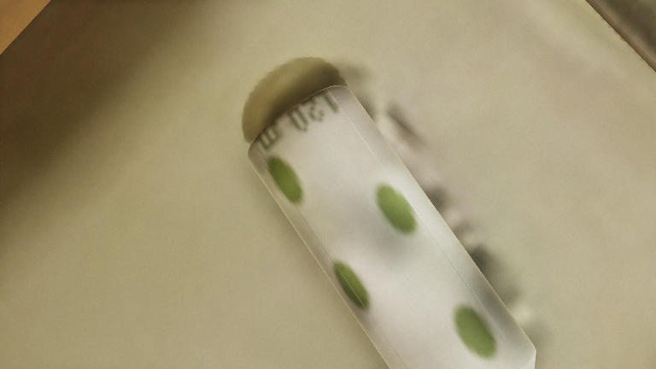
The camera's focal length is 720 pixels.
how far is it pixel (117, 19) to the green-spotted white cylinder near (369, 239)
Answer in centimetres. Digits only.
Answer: 11.9
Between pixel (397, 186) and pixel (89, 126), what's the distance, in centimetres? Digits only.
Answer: 10.8
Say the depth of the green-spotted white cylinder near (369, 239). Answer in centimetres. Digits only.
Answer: 19.0
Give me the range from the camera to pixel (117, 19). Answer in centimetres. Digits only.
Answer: 24.2
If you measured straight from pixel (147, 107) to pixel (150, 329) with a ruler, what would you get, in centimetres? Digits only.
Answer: 7.2
